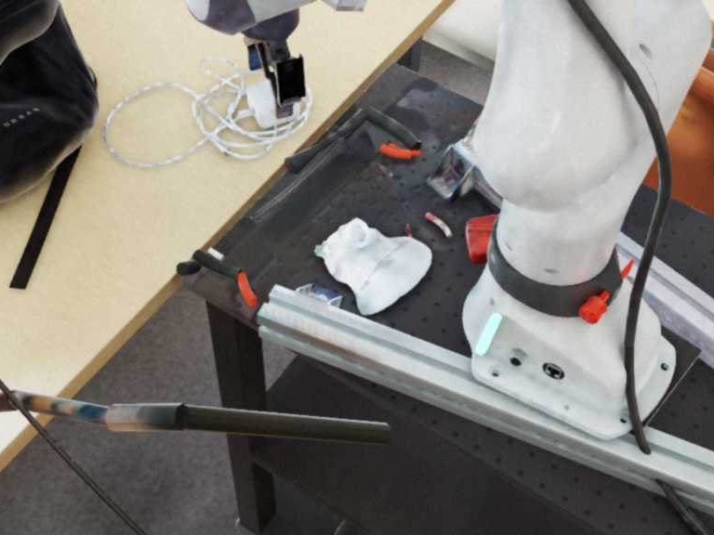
**Question:** Compute the depth of the white charging cable at pixel (x=217, y=143) in camera coordinates. No need to be exact.
**Answer:** 132 cm

**Question:** Out of the point at (x=680, y=200) and the point at (x=382, y=385), which is closer in?
**Answer:** the point at (x=382, y=385)

**Question:** Can you tell how far the point at (x=419, y=407) is from the camera? No need to be exact.
**Answer:** 113 cm

**Question:** Distance of the point at (x=249, y=316) from the lens? No need to be exact.
**Answer:** 119 cm

